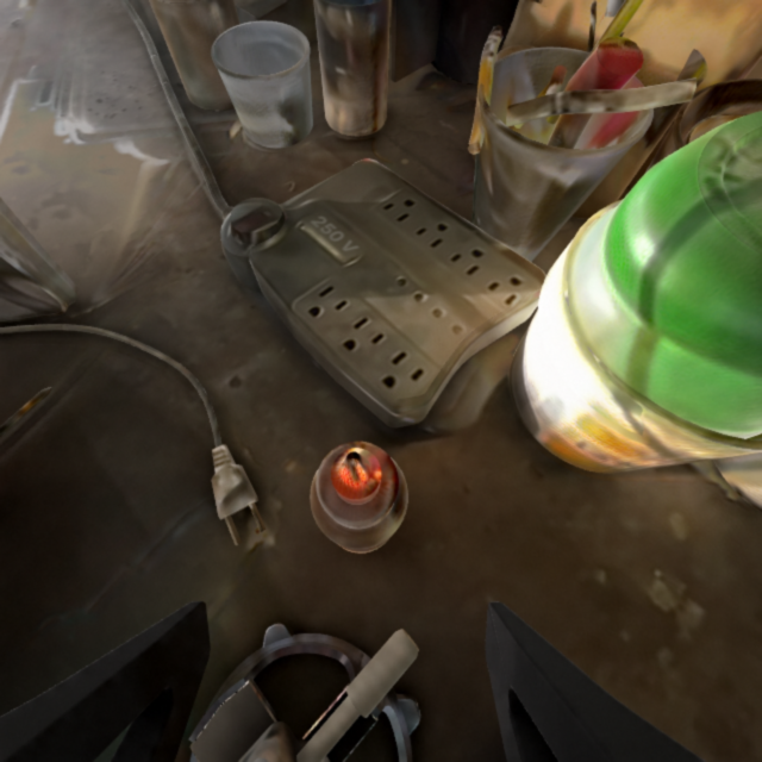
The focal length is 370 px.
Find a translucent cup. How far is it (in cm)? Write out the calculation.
Pixel: (278, 117)
Endpoints: (226, 86), (310, 82)
Apparent span = sqrt((310 - 226)**2 + (86 - 82)**2) = 84 px
Physical span ~ 5.8 cm
Depth = focal length * physical span / apparent span = 370 * 5.8 / 84 = 25.5 cm
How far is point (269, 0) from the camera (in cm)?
31.3
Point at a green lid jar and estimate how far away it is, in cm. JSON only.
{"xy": [667, 448], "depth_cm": 13.4}
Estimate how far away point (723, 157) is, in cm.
10.1
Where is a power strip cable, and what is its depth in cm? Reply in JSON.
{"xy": [216, 189], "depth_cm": 26.6}
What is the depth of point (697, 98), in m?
0.194
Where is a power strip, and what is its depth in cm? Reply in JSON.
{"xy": [381, 280], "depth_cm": 20.4}
